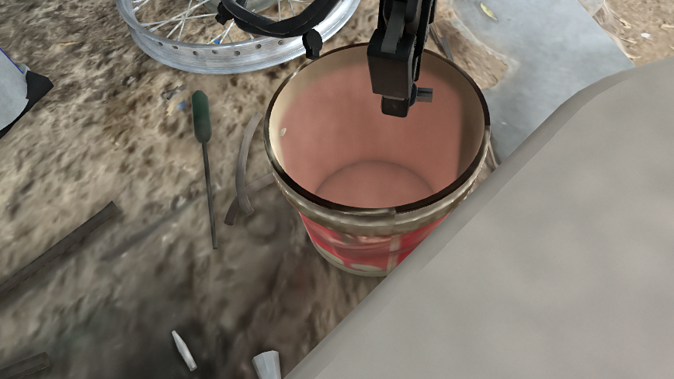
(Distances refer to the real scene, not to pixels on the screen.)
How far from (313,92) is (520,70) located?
1.750 ft

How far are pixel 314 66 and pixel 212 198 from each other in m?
0.246

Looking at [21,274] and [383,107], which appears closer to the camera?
[383,107]

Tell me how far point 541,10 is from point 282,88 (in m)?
0.732

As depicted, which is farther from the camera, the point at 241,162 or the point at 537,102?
the point at 537,102

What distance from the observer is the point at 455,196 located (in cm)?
43.4

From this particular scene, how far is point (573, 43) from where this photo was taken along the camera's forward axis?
37.63 inches

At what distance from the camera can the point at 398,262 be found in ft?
1.817

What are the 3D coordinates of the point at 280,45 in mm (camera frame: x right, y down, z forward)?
(-89, -227, 793)

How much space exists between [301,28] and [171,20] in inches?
29.68

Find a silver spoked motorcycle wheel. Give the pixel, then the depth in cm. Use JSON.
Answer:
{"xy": [227, 53], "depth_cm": 78.5}

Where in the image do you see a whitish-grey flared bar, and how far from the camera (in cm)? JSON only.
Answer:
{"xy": [268, 365], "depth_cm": 52.5}

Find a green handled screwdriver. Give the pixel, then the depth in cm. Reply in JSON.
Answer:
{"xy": [203, 108], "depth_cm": 73.5}

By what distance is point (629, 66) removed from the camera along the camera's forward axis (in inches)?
36.03

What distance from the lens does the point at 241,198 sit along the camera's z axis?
650mm

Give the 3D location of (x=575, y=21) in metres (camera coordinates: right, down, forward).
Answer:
(0.459, -0.324, 0.988)

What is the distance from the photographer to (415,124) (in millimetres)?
598

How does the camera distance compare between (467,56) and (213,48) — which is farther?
(467,56)

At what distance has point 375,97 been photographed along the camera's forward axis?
1.916ft

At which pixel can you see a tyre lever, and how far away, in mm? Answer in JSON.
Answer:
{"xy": [22, 366], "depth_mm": 550}

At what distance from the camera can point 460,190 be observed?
436mm
